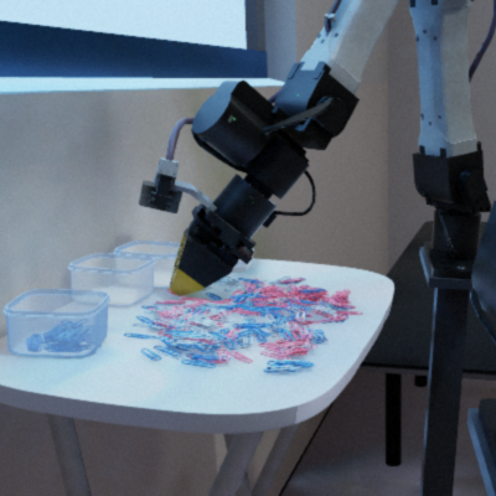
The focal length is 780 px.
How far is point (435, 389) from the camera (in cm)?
106.3
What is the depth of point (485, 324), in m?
0.42
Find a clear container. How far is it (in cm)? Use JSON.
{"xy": [53, 325], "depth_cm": 63.3}
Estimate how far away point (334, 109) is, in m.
0.83
